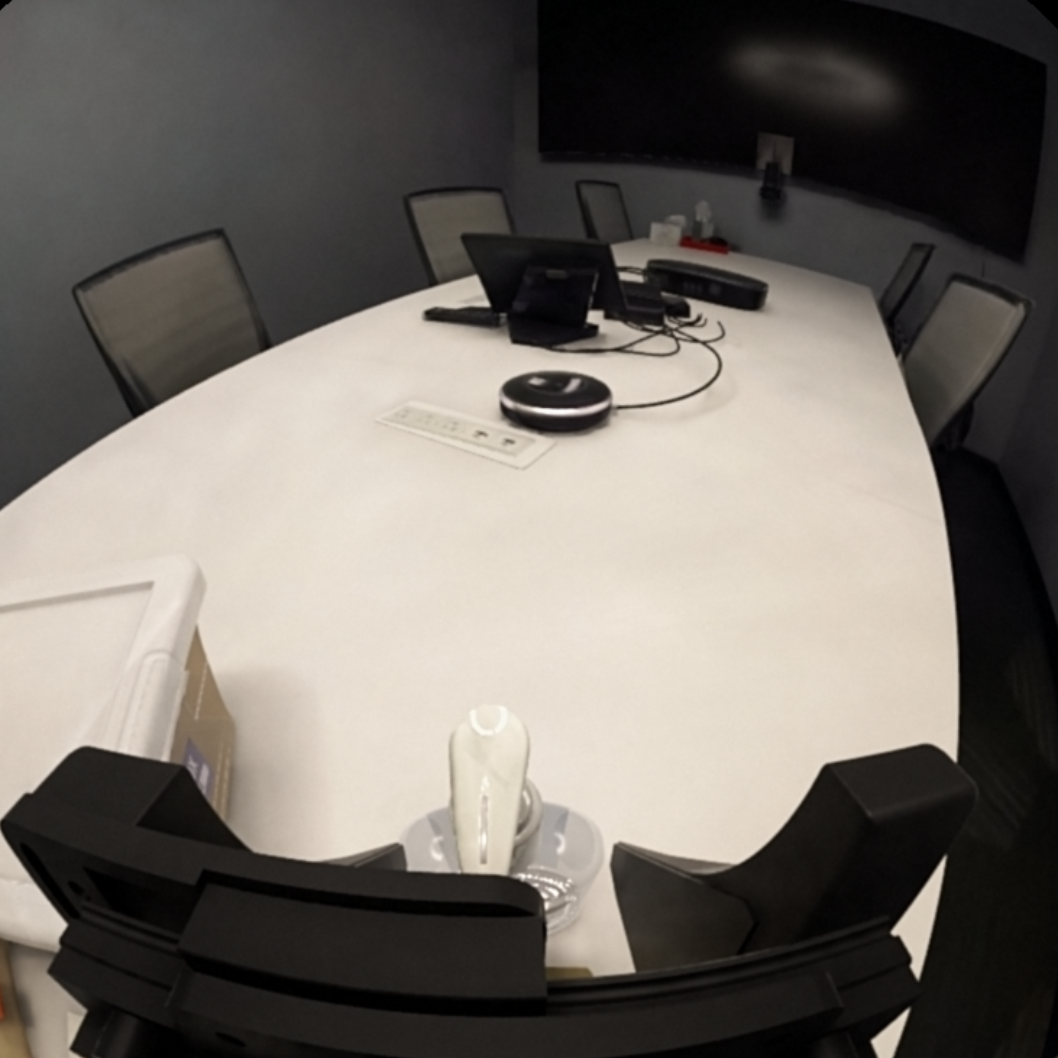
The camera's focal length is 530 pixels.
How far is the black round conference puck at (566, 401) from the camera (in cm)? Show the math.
Physical size ≈ 13.0 cm
Edges: (499, 401), (611, 401)
Size in the image = 611 − 499 = 112 px
Distance = focal length × physical size ÷ size in the image = 530 × 13.0 ÷ 112 = 61.5 cm
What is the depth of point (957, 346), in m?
0.87
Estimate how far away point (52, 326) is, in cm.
104.7
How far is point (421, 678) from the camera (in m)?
0.33
